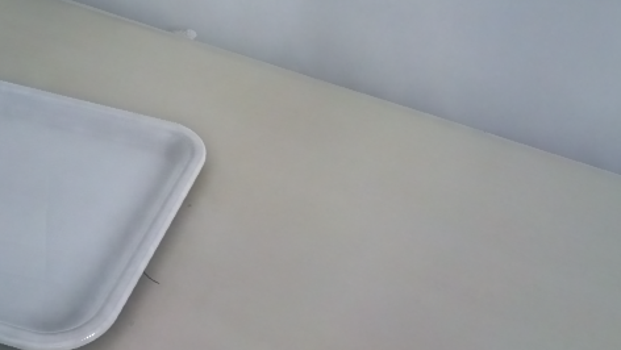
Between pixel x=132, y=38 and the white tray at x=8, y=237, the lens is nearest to the white tray at x=8, y=237.
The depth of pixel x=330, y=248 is 47 cm.
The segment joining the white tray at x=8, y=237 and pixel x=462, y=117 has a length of 32 cm.
